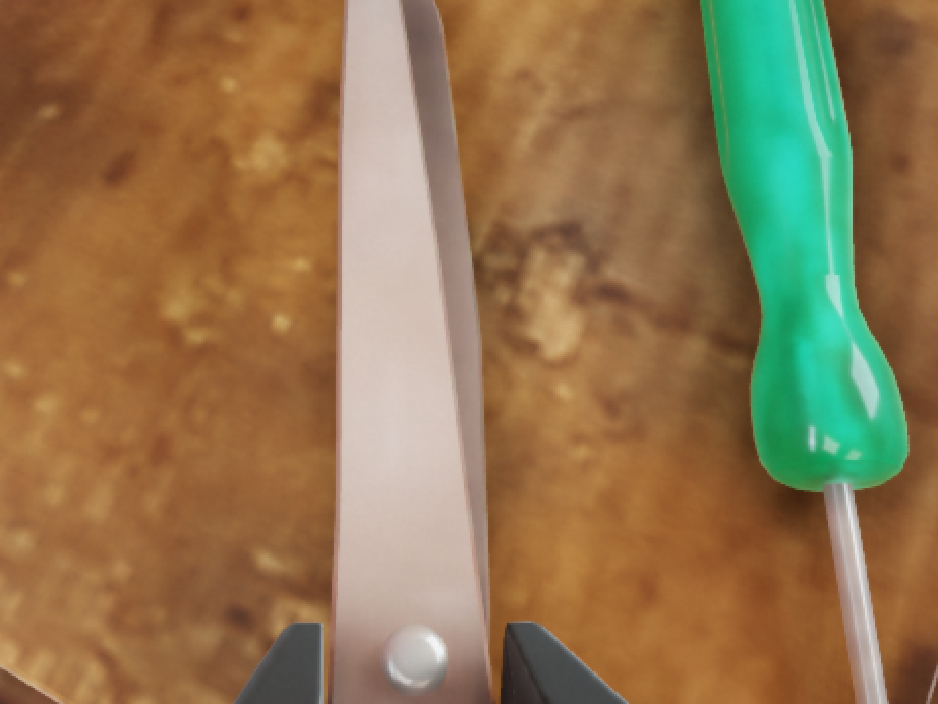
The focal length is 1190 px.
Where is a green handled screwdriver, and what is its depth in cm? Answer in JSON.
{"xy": [827, 389], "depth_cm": 12.7}
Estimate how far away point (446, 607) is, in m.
0.106
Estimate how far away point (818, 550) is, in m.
0.134
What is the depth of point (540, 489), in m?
0.138
